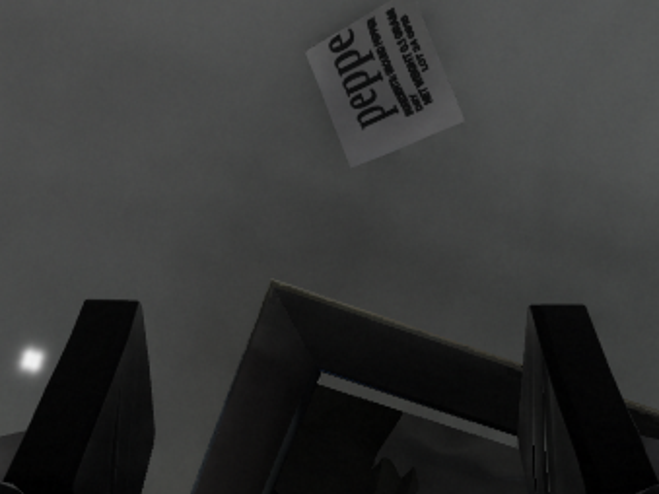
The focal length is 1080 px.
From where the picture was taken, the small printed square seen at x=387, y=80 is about 217 mm away.
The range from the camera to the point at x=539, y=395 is 121 mm.
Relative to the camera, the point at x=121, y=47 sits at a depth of 222 mm.
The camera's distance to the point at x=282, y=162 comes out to 230 mm.
